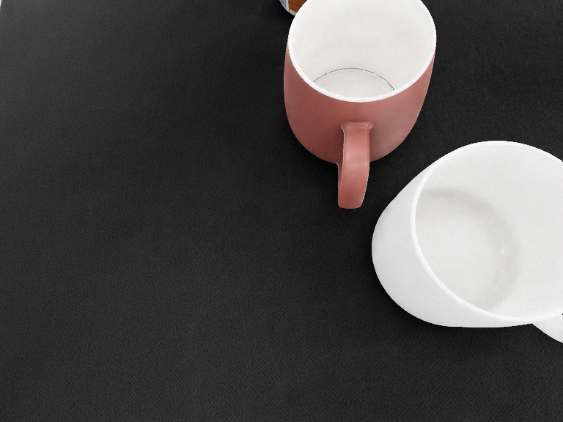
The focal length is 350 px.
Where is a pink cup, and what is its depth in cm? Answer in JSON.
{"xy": [330, 108], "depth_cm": 19.0}
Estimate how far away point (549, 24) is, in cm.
27.7
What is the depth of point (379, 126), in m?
0.200
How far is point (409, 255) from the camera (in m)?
0.164
